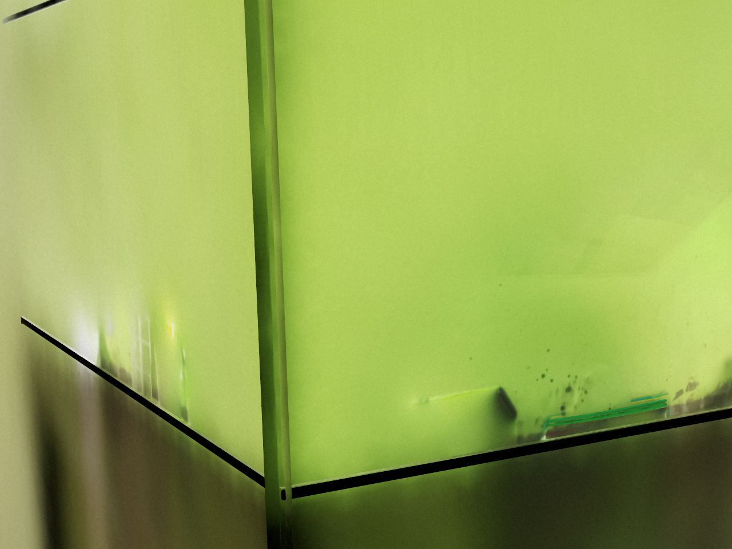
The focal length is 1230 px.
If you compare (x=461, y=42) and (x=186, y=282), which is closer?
(x=461, y=42)

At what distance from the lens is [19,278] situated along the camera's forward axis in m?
3.005

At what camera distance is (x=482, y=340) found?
1.702 metres

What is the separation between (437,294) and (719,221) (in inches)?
19.84

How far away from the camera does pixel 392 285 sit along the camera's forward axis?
1627mm

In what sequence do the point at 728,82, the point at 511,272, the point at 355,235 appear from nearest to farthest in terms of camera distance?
the point at 355,235, the point at 511,272, the point at 728,82

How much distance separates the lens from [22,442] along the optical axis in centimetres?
316.9

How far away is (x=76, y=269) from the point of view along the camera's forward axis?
8.139 ft

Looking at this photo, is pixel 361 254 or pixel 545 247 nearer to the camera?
pixel 361 254

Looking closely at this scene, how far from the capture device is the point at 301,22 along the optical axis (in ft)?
5.013

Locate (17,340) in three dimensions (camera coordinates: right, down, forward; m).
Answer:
(-0.879, 0.167, 3.102)

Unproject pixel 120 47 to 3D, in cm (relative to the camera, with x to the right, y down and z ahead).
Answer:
(-41.3, -38.1, 206.7)

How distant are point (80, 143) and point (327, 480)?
1.037m

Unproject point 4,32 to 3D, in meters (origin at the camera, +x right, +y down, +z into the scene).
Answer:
(-0.856, -0.572, 2.910)

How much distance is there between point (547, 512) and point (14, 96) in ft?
5.637

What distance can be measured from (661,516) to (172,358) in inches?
31.49

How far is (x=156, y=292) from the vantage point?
2005 mm

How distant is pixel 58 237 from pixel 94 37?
0.550 meters

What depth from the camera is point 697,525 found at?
1.921 metres

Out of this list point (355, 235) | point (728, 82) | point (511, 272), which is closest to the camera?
point (355, 235)

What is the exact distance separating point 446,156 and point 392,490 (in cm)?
45.6

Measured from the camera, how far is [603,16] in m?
1.736
